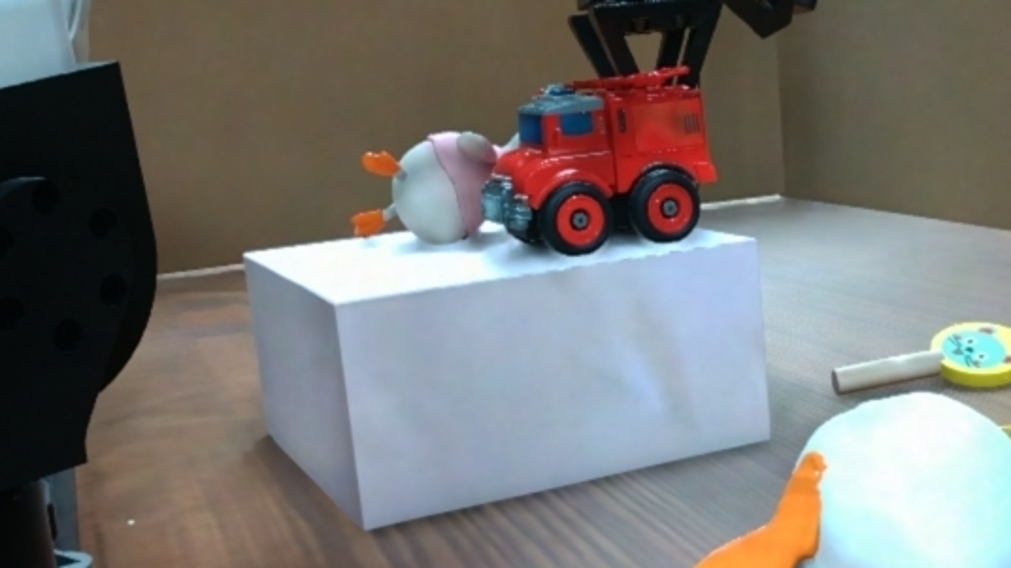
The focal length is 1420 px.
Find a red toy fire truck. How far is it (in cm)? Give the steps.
Location: (534, 191)
Opposite edges: (488, 182), (707, 150)
Apparent size = sqrt((707 - 488)**2 + (182 - 150)**2) = 221 px
Actual size ~ 9.8 cm
Distance = focal length * actual size / apparent size = 1420 * 9.8 / 221 = 63.0 cm
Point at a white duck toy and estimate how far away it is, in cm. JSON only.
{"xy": [925, 538], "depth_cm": 37.6}
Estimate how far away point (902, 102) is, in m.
1.312
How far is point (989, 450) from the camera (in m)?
0.387
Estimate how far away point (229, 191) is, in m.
1.310
